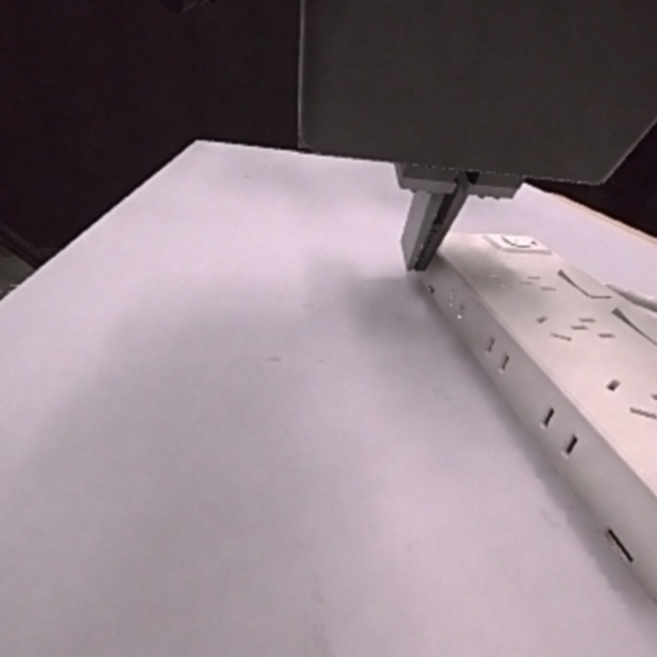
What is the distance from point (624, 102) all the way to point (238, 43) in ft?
4.77

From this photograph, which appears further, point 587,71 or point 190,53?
point 190,53

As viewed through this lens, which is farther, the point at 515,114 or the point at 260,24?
the point at 260,24

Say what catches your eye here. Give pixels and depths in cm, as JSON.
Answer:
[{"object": "white power strip", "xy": [650, 424], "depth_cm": 11.3}]

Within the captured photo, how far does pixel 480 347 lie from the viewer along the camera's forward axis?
177 mm

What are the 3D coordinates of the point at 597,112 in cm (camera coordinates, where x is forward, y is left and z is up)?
(14.1, -10.4, 8.3)

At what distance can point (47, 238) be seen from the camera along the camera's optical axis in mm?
1688

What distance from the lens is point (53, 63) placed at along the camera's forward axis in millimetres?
1392

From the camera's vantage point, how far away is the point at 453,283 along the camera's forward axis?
20.6cm

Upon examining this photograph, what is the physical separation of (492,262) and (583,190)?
146.3 centimetres

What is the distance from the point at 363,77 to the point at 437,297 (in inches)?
4.87

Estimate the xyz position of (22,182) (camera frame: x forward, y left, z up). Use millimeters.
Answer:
(1571, 1028, 513)

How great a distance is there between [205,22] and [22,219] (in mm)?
966

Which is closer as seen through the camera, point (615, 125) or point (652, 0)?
point (652, 0)

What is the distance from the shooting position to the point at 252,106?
1374 millimetres

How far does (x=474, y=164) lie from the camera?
0.531 feet

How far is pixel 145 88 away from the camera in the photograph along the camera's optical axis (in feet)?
4.58

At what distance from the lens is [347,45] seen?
12.4 cm
